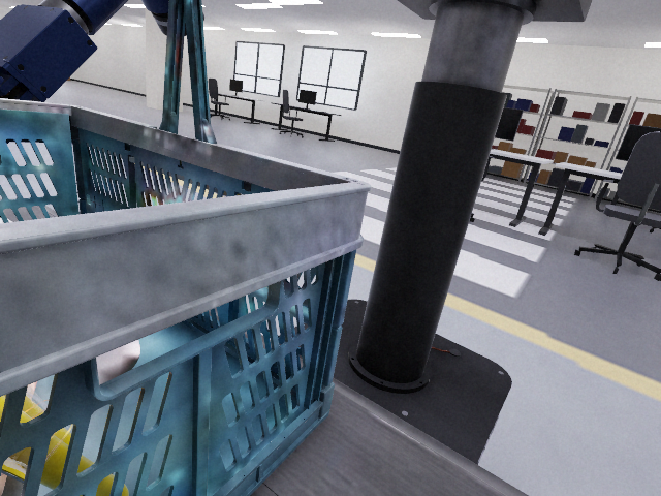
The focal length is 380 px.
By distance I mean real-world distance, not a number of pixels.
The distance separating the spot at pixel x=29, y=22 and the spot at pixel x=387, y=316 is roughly 66.5cm.
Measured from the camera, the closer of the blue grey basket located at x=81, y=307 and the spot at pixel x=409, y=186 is the blue grey basket located at x=81, y=307.
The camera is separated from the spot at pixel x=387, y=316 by 75.4cm.
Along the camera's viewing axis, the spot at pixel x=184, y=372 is 12.8cm out.
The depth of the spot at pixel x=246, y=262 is 12.5cm.
